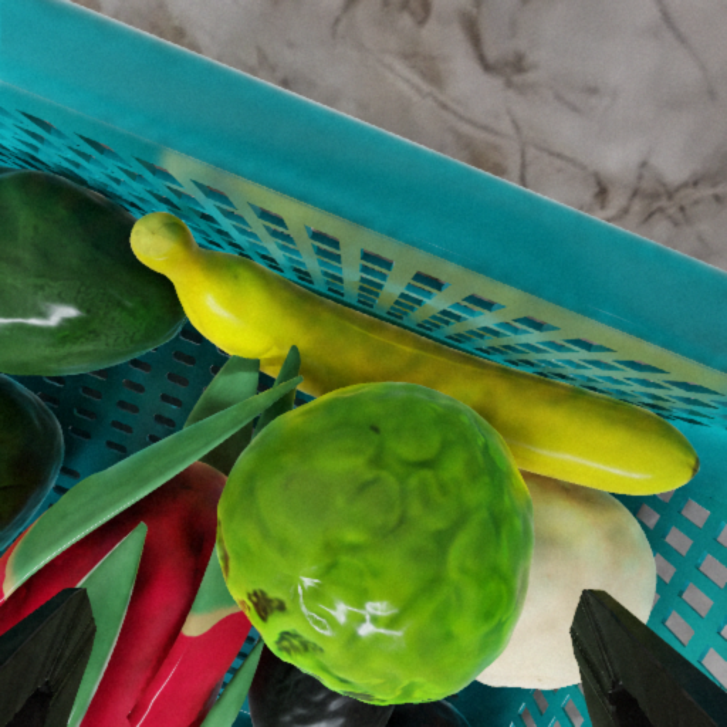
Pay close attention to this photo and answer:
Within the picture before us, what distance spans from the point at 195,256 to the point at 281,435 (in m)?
0.049

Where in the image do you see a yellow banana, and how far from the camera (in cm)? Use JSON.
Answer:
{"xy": [249, 291], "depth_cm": 13.1}

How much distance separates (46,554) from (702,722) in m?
0.136

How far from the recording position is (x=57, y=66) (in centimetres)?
6.5

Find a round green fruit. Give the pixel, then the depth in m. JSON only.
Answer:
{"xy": [418, 490], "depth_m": 0.091}

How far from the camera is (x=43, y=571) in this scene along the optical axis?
125 mm

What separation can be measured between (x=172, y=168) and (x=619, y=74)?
0.152m

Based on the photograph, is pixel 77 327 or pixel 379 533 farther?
pixel 77 327

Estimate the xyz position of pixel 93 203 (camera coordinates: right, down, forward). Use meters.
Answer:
(-0.074, -0.044, 0.131)

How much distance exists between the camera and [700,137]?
15.9 cm

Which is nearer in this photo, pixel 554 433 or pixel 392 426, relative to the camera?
pixel 392 426

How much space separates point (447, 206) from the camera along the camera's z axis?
66 millimetres

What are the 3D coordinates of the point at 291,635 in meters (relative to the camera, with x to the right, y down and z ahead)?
(-0.014, 0.055, 0.096)

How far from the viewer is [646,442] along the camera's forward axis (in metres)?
0.126

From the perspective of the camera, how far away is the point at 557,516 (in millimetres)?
138

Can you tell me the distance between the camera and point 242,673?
0.461ft

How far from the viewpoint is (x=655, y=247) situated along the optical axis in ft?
0.221

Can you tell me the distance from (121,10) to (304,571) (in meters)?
0.186

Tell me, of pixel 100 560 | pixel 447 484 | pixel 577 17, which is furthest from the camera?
pixel 577 17
